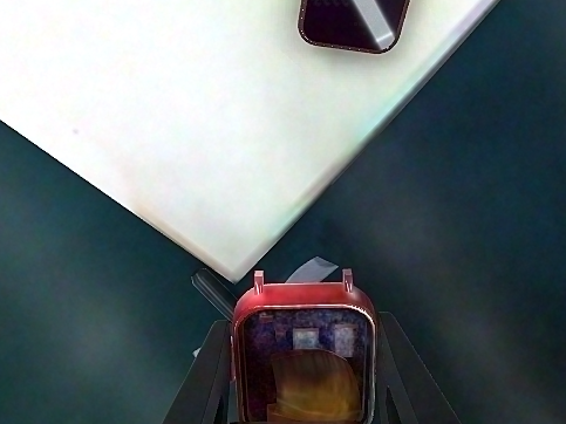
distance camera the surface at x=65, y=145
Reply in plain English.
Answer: The surface at x=65, y=145 sits about 15.7 cm away.
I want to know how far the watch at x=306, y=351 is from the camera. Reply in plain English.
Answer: Close to 11.4 cm.
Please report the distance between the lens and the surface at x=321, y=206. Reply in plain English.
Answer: Close to 16.8 cm.
